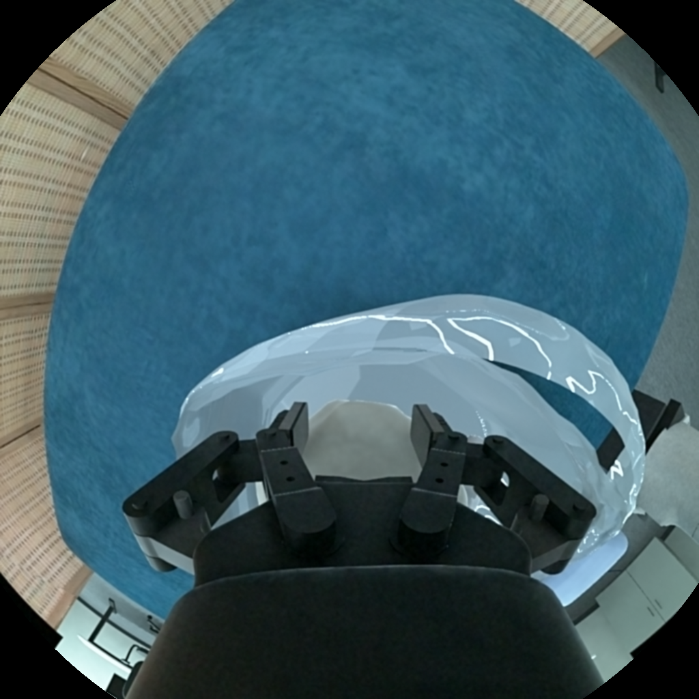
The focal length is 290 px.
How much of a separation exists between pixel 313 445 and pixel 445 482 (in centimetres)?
10.0

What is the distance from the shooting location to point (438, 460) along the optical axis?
83 millimetres

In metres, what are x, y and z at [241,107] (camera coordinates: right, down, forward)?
(-0.100, -0.225, 0.189)

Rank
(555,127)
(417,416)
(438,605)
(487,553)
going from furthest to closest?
(555,127) → (417,416) → (487,553) → (438,605)

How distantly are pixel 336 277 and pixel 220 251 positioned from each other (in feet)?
0.336

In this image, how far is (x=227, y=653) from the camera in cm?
1.5

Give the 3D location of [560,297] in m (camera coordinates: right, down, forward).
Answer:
(0.199, -0.049, 0.220)

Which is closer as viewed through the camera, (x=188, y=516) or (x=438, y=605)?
(x=438, y=605)

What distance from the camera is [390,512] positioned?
0.068 meters

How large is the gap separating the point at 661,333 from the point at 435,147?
1744mm

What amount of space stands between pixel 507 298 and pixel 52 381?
564 millimetres

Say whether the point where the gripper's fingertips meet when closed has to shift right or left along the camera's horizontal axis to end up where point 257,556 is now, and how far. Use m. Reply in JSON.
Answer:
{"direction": "left", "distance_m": 0.026}

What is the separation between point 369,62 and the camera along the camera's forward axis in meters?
0.177

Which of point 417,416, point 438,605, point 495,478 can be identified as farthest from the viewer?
point 417,416

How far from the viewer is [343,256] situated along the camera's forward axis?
0.219 m

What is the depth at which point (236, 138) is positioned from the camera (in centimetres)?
19.7

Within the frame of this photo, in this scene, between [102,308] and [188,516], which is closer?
[188,516]

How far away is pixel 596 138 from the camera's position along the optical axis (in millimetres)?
178

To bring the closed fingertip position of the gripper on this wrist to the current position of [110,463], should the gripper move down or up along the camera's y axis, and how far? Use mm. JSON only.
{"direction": "down", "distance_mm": 114}

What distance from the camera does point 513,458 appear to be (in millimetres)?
88

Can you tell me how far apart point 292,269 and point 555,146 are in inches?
11.45

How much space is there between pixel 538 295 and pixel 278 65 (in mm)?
332

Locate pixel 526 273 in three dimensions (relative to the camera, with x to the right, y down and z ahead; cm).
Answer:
(15.6, -6.7, 21.7)

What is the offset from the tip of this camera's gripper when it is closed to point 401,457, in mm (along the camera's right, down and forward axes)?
(25, 24, 7)

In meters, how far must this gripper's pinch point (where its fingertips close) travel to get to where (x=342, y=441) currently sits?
0.018

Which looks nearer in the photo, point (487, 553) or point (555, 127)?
point (487, 553)

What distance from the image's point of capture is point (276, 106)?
19.0 centimetres
